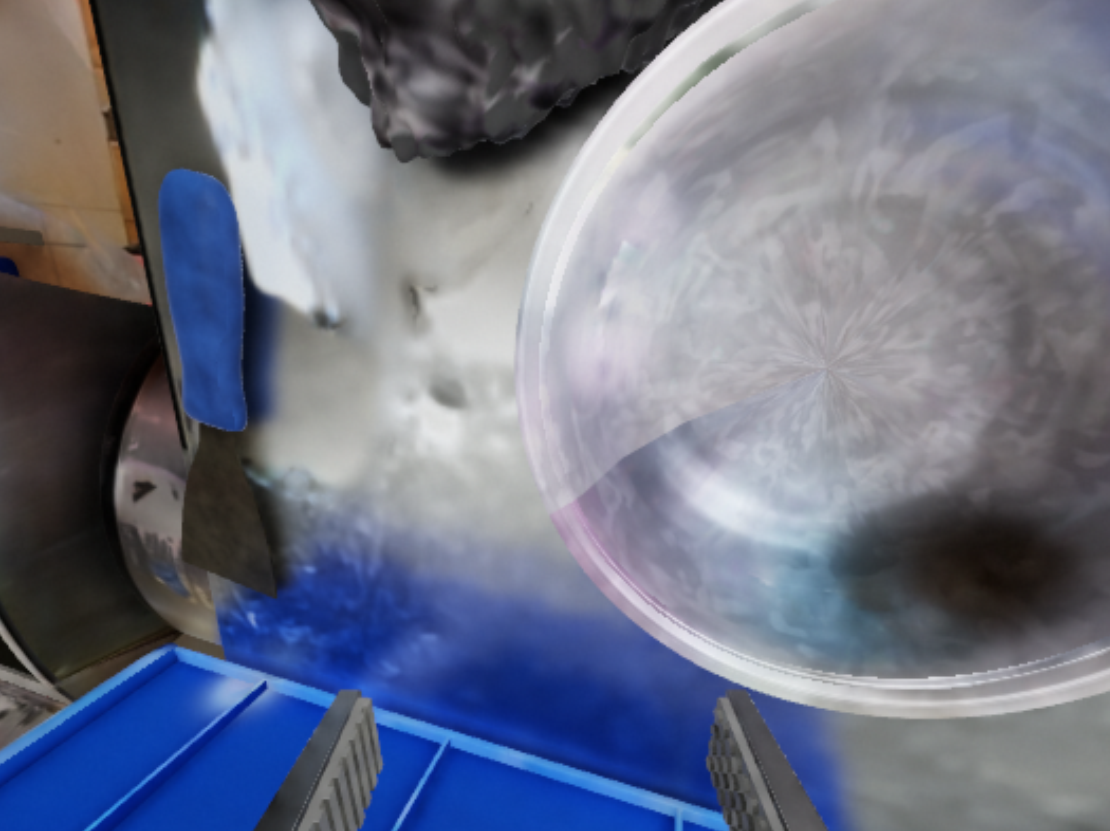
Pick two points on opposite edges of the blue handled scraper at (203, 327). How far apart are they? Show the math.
Actual size: about 19.8 cm
Edges: (187, 169), (230, 581)
Apparent size = sqrt((230 - 187)^2 + (581 - 169)^2) = 414 px
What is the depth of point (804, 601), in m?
0.16
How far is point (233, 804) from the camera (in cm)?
22.7
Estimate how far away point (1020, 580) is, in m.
0.14
